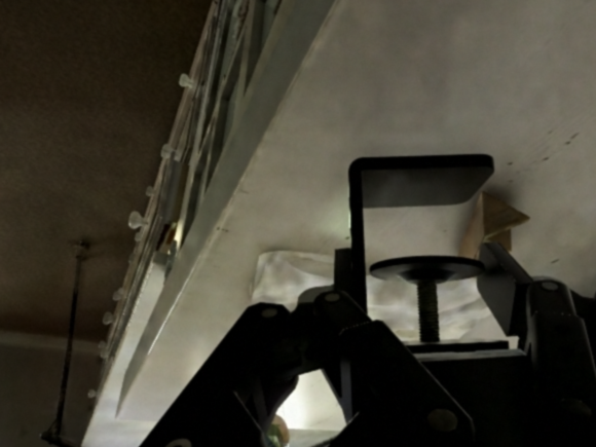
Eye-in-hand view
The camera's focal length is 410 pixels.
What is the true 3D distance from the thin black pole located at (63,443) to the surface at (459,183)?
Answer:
around 180.8 cm
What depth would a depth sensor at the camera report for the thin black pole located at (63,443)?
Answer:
around 151.1 cm
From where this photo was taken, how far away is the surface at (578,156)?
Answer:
around 19.6 cm
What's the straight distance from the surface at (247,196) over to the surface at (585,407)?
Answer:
around 18.4 cm
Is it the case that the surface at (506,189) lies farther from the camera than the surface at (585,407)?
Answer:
yes
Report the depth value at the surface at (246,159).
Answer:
around 21.8 cm
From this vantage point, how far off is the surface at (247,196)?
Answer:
around 22.4 cm
